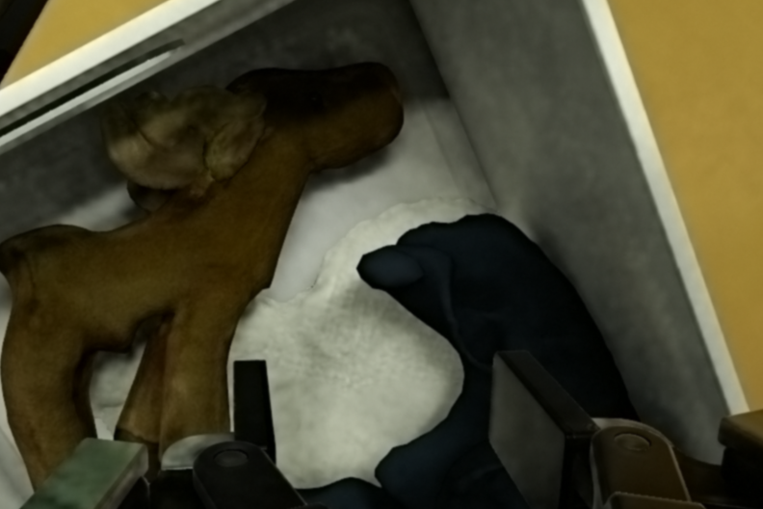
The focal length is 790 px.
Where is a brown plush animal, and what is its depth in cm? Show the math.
Position in the image: (276, 120)
Endpoints: (31, 483), (267, 67)
Span in pixels = √((267 − 31)² + (483 − 67)²) = 478 px
True span ≈ 18.2 cm
Depth = focal length × true span ÷ span in pixels = 790 × 18.2 ÷ 478 = 30.1 cm
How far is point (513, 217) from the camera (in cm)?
33.2
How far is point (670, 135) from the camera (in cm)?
35.0
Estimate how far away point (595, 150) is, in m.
0.211
